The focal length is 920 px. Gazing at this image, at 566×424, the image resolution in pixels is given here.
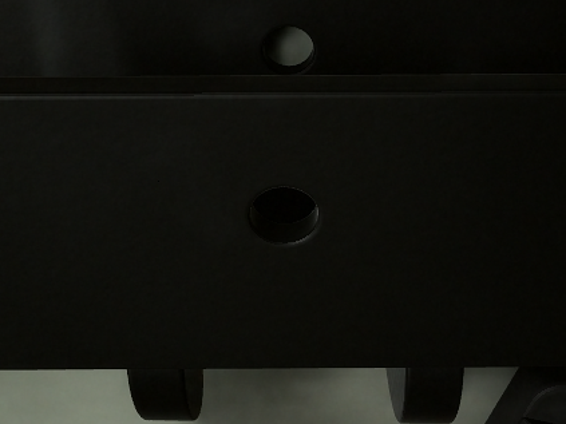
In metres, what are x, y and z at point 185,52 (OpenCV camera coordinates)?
(-0.011, -0.018, 0.104)

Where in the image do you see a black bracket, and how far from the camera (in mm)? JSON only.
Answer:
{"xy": [404, 237], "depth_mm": 78}

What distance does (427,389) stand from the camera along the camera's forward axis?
0.332 ft

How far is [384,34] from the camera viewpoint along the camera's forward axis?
102 mm

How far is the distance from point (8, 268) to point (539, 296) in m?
0.047

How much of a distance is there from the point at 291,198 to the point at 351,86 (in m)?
0.037

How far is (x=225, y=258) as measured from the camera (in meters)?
0.080

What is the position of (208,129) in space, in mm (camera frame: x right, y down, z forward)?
(-6, -6, 72)

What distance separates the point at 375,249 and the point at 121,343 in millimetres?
26

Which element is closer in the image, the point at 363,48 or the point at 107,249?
the point at 107,249

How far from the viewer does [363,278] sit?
3.20 inches

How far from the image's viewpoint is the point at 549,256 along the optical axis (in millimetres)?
80

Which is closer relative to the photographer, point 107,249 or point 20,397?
point 107,249

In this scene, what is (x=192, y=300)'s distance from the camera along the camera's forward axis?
0.083 meters

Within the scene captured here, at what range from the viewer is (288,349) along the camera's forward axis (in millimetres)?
87

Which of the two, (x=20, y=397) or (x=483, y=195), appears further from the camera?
(x=20, y=397)

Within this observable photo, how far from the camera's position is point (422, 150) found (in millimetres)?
73
